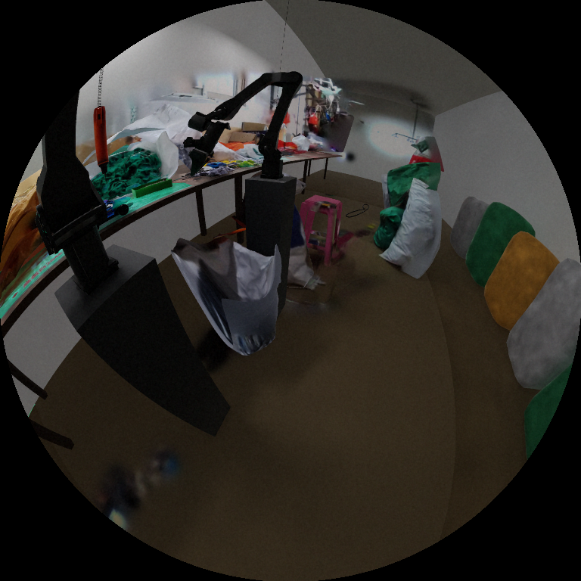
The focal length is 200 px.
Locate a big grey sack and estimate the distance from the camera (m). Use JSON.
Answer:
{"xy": [424, 222], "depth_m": 1.221}

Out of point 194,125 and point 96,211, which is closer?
point 96,211

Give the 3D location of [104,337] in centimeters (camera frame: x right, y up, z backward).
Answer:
(-22.0, -5.5, -16.0)

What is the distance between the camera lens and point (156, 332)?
25.5cm

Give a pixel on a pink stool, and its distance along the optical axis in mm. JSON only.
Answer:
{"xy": [333, 213], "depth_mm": 1183}

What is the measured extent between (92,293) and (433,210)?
5.937 feet

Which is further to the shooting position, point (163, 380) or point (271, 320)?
point (271, 320)

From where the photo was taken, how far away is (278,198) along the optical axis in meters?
0.608

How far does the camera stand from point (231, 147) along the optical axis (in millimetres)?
1247

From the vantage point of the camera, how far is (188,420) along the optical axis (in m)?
0.381

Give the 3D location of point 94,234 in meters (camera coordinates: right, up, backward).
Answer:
(-0.229, 0.065, -0.148)

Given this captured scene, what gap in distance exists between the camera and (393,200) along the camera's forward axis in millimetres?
1645

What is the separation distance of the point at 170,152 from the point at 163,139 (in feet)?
0.218

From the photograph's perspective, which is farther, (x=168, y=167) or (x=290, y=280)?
(x=290, y=280)

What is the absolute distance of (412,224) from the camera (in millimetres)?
1270

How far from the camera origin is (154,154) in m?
0.616

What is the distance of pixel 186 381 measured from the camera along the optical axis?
356 millimetres

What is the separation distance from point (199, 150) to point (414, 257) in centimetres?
156.3

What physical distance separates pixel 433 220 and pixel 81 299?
5.924 feet
